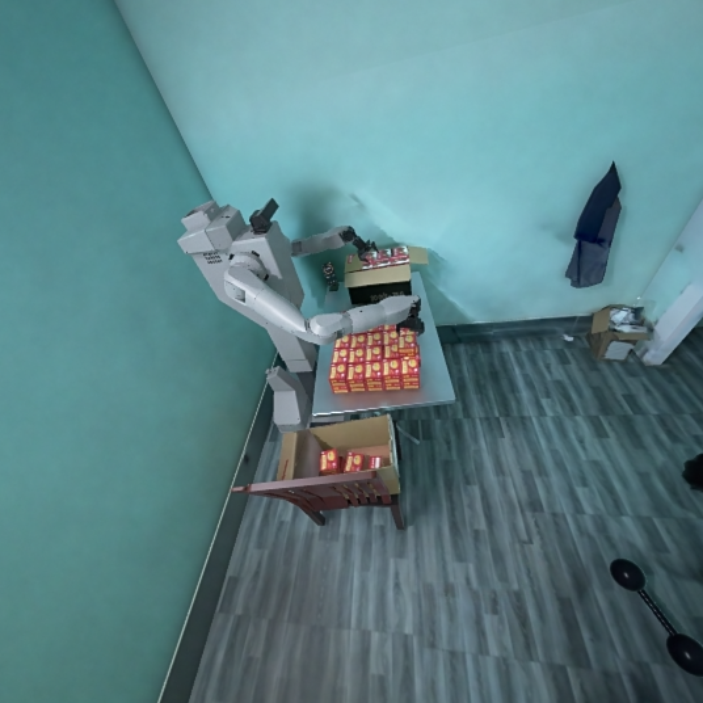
Camera-to-surface at column 659, row 188 range?
(A) 176cm
(B) 81cm
=> A
Quick one: the black double-ended rod @ column 699, row 665 or the dark hanging cloth @ column 598, row 206, which is farther out from the camera?
(A) the black double-ended rod
(B) the dark hanging cloth
=> B
What's the depth of the chair @ column 319, row 489 in this frame?
(A) 57cm
(B) 266cm
(C) 123cm
(D) 26cm
=> C
Report the depth value at the cardboard carton @ column 383, row 286.
(A) 109cm
(B) 203cm
=> B
Guess how far the surface at column 112, row 247 is from the lens.
(A) 32cm
(B) 16cm
(C) 131cm
(D) 65cm
=> C
